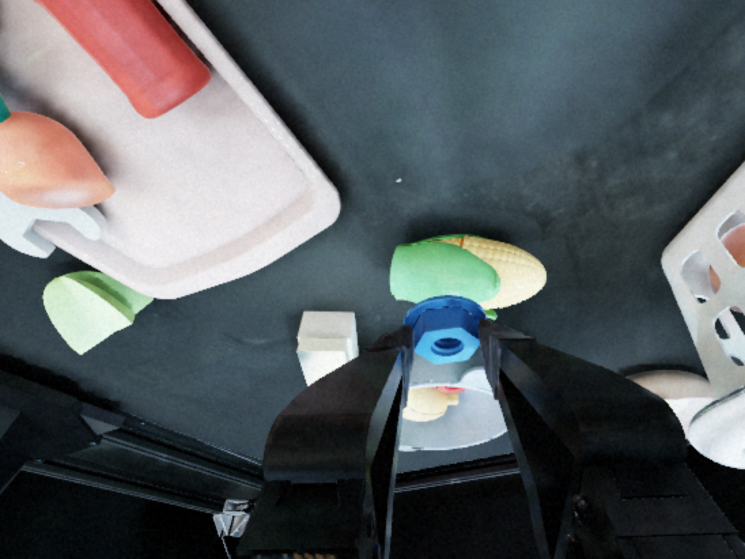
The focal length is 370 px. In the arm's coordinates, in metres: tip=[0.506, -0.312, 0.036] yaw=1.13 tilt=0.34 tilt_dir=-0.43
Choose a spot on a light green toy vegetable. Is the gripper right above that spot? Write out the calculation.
Light green toy vegetable: pixel (112, 306)
Where the gripper would land: (434, 214)
Error right in the image ≈ -0.187 m
Error up in the image ≈ -0.037 m
Image right, in the arm's axes = (cos(yaw), sin(yaw)) = (cos(1.13), sin(1.13)) = (0.427, 0.904)
Image up, in the arm's axes = (-sin(yaw), cos(yaw)) = (-0.904, 0.427)
Move = error right · image right + error up · image up = -0.187 · (0.427, 0.904) + (-0.037) · (-0.904, 0.427) = (-0.046, -0.185) m
New position = tip + move = (0.506, -0.312) + (-0.046, -0.185) = (0.460, -0.497) m
Distance to move = √((-0.046)² + (-0.185)²) = 0.191 m
Lined up (within 0.02 m)? 0.191 ≥ 0.02, so no
